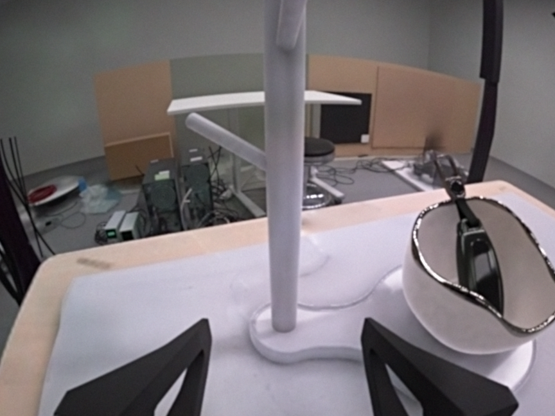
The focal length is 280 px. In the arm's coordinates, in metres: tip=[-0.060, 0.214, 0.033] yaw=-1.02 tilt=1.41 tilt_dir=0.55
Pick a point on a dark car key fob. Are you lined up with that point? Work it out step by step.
Dark car key fob: at (470, 269)
Where the gripper would land if lowered straight down: (285, 401)
Error right in the image ≈ 0.138 m
Error up in the image ≈ 0.054 m
Image right, in the arm's axes = (cos(yaw), sin(yaw)) = (cos(-1.02), sin(-1.02)) = (0.523, -0.852)
Image up, in the arm's axes = (-sin(yaw), cos(yaw)) = (0.852, 0.523)
Move = error right * image right + error up * image up = 0.138 * (0.523, -0.852) + 0.054 * (0.852, 0.523) = (0.118, -0.089) m
Target = tip + move = (-0.060, 0.214) + (0.118, -0.089) = (0.058, 0.125) m
Distance to move = sqrt(0.118^2 + (-0.089)^2) = 0.148 m
Lined up (within 0.02 m)? 0.148 >= 0.02, so no
